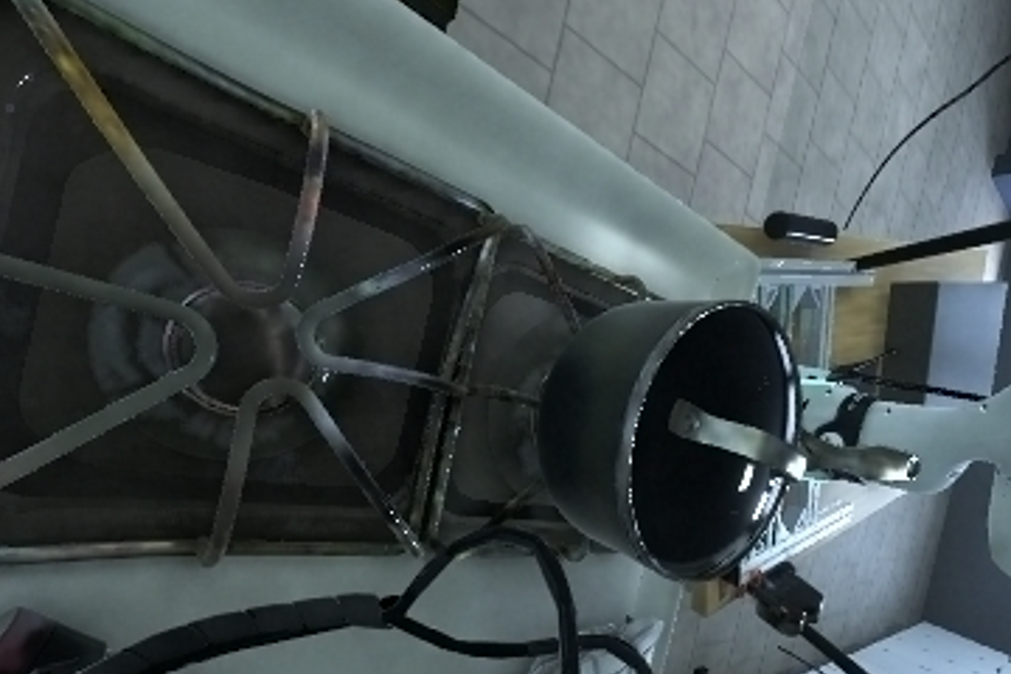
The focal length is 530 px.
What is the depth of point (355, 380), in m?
0.313
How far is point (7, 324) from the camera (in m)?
0.217
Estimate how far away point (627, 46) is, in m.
1.504
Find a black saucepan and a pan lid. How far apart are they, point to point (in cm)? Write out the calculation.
Black saucepan: at (577, 439), depth: about 28.3 cm
Pan lid: at (709, 515), depth: about 29.7 cm
Gap in the image plane: about 8.6 cm
Depth gap = 29.7 - 28.3 = 1.4 cm
Total distance = sqrt(gap in the image plane^2 + depth gap^2) = sqrt(8.6^2 + 1.4^2) = 8.7 cm
